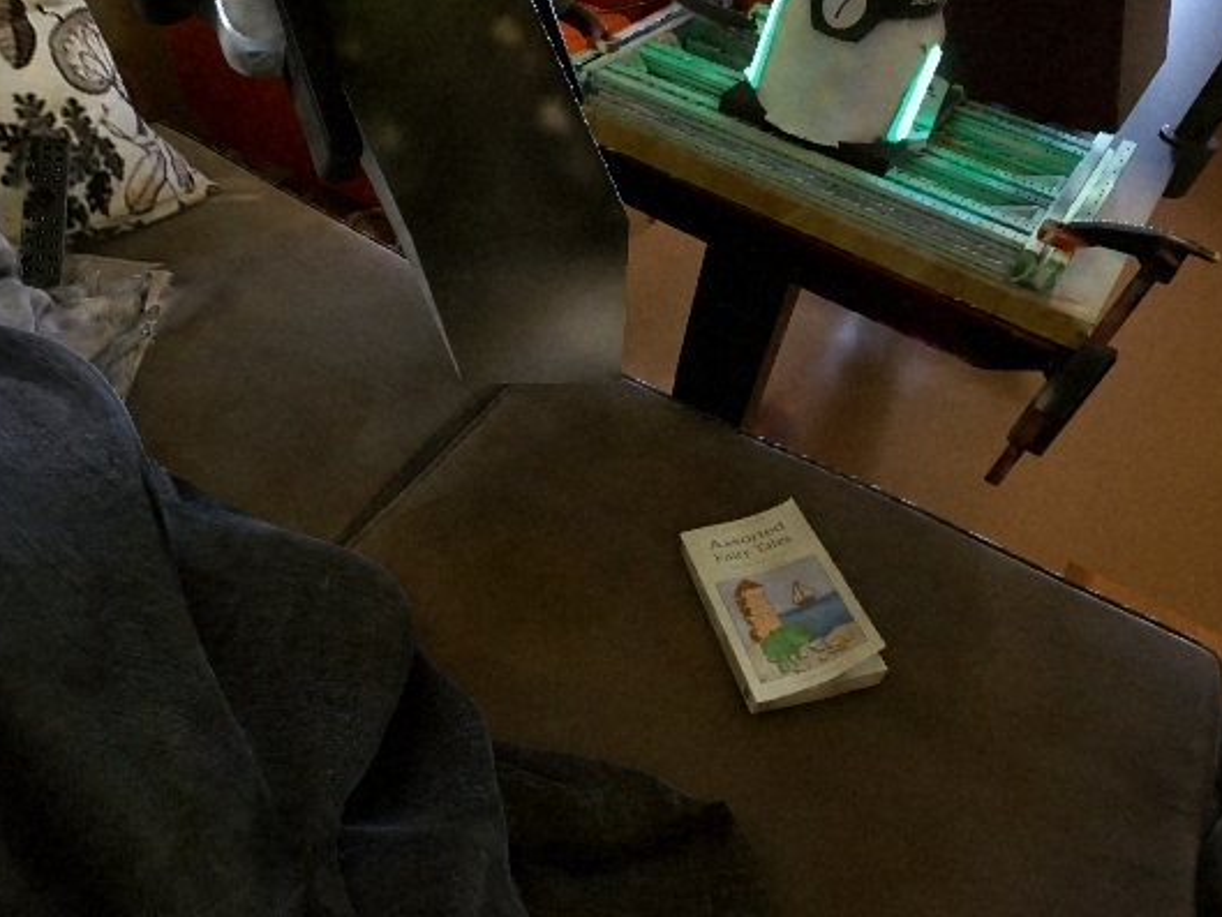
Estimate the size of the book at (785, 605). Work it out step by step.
Actual size ≈ 19.5 cm
Edge pixels: (748, 517), (825, 697)
Size in pixels = √((825 - 748)² + (697 - 517)²) = 196 px
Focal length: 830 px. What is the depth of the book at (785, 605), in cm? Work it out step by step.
Depth = focal length × actual size / size in pixels = 830 × 19.5 / 196 = 82.6 cm
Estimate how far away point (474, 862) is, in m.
0.384
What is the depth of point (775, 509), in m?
0.855
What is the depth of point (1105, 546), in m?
1.476
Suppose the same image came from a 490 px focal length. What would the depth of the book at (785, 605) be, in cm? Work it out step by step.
Depth = focal length × actual size / size in pixels = 490 × 19.5 / 196 = 48.8 cm
